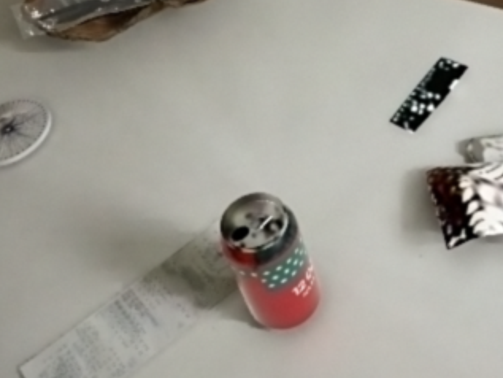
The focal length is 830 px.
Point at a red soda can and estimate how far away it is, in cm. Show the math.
Location: (278, 278)
Endpoints: (234, 277), (305, 244)
Apparent size = √((305 - 234)² + (277 - 244)²) = 78 px
Actual size ≈ 6.4 cm
Distance = focal length · actual size / apparent size = 830 · 6.4 / 78 = 68.1 cm
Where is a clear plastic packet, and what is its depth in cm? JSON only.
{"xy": [43, 13], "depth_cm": 102.2}
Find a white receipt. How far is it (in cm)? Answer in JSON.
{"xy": [181, 275], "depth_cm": 78.3}
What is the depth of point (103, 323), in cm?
76.4
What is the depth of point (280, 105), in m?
0.92
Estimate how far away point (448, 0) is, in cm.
98.2
